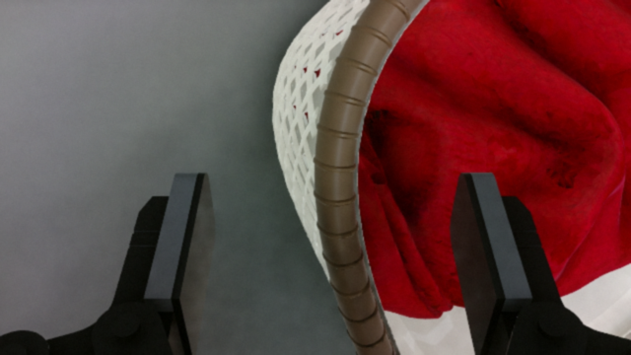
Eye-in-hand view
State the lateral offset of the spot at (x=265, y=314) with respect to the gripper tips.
left 2.8 cm
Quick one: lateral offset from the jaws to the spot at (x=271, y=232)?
left 2.5 cm
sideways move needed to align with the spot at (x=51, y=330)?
left 12.1 cm
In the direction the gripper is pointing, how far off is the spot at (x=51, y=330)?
6.1 cm
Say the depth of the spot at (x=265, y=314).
32.3 cm
